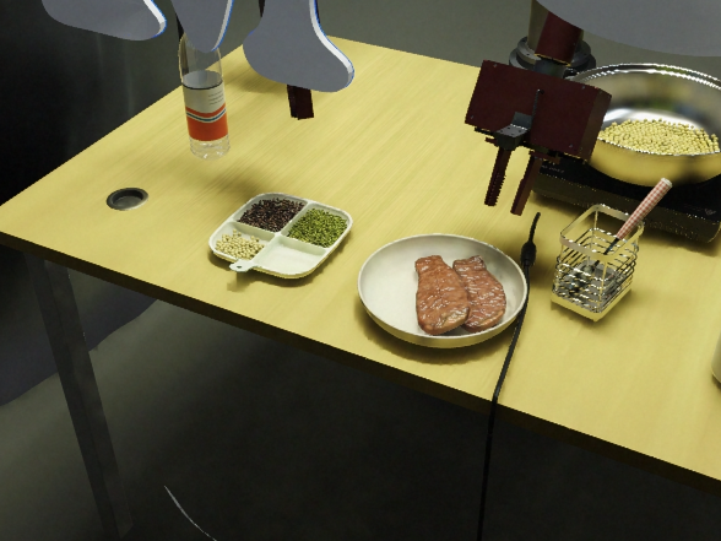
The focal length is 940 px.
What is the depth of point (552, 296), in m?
1.185
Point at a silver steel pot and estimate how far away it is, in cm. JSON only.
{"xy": [638, 96], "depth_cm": 145.2}
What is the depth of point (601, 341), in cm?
113.6
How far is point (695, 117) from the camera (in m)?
1.425
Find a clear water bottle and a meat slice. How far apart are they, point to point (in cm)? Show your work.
Clear water bottle: pixel (195, 65), depth ≈ 136.0 cm
Meat slice: pixel (440, 303), depth ≈ 115.2 cm
Gap across the image ≈ 48.3 cm
Depth gap = 136.0 - 115.2 = 20.8 cm
Straight-line distance = sqrt(gap across the image^2 + depth gap^2) = sqrt(48.3^2 + 20.8^2) = 52.6 cm
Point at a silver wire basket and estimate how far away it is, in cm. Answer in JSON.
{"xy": [606, 295], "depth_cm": 119.2}
